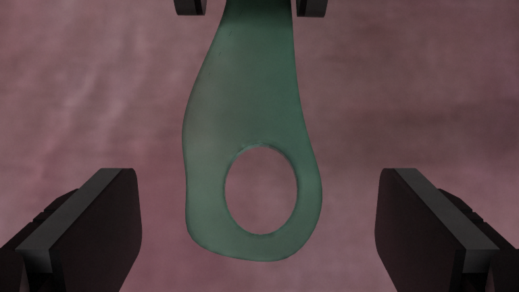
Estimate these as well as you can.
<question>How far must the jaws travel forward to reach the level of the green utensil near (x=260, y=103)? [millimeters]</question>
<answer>14mm</answer>
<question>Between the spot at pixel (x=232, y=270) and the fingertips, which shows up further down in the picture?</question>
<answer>the spot at pixel (x=232, y=270)</answer>
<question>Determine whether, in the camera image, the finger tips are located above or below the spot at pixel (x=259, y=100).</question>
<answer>below</answer>
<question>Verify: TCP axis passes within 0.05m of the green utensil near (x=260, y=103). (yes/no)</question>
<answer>yes</answer>
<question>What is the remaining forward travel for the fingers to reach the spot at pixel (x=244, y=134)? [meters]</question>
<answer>0.010m</answer>
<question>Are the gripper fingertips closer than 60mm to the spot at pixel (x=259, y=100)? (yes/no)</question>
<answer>yes</answer>
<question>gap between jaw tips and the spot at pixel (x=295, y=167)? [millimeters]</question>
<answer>14mm</answer>
